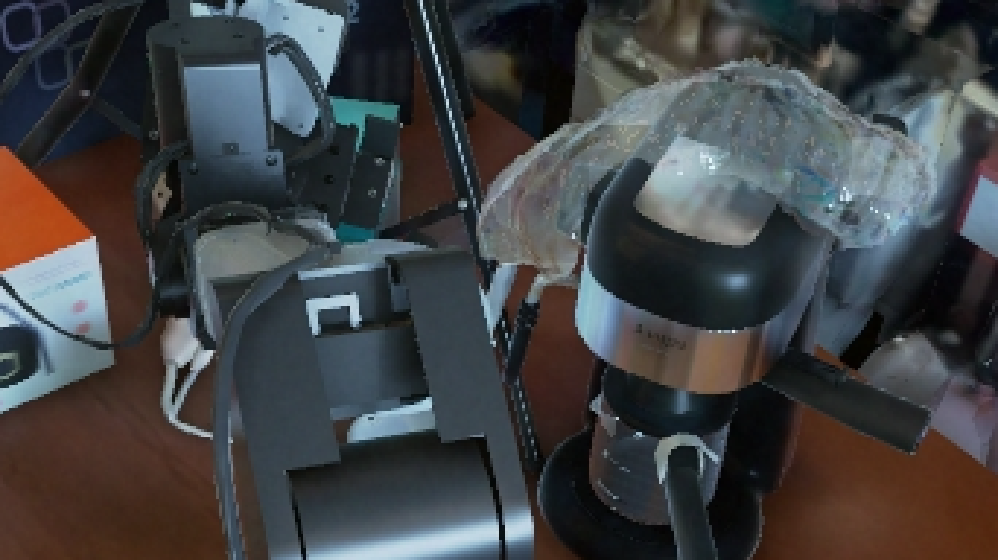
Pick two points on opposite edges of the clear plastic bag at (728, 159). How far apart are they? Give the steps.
True span ≈ 26.0 cm
Endpoints: (487, 184), (915, 141)
Span in pixels = √((915 - 487)² + (184 - 141)²) = 430 px
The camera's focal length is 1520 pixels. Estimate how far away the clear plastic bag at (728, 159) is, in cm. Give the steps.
Distance from the camera = focal length · true span / span in pixels = 1520 · 26.0 / 430 = 91.9 cm
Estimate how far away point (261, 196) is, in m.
0.759
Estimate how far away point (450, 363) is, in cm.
52.7
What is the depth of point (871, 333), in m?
2.739
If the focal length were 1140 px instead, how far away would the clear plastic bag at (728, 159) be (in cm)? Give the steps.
Distance from the camera = focal length · true span / span in pixels = 1140 · 26.0 / 430 = 68.9 cm
